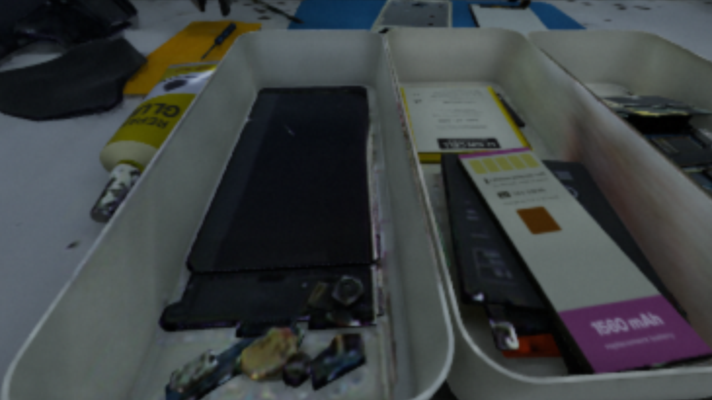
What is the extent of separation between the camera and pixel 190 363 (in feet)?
0.333

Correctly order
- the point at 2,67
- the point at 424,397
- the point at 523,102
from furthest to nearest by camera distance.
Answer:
the point at 2,67
the point at 523,102
the point at 424,397

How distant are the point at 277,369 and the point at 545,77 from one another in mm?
190

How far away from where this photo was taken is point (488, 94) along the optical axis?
212mm

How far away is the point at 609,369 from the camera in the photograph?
0.268ft

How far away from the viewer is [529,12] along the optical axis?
1.122 feet

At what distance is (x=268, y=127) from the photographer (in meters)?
0.188

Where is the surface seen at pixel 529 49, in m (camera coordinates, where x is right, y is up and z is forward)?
(0.106, 0.091, 0.191)

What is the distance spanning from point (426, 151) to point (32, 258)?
0.172m

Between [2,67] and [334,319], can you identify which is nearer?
[334,319]

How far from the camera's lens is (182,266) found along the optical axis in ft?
0.416

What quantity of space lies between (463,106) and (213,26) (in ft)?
0.867

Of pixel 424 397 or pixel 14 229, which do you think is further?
pixel 14 229

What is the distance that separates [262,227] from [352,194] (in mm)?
40

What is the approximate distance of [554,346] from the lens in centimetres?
9.9

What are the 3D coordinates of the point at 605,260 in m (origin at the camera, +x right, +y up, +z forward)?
(0.082, -0.019, 0.104)

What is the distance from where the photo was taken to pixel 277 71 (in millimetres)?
224
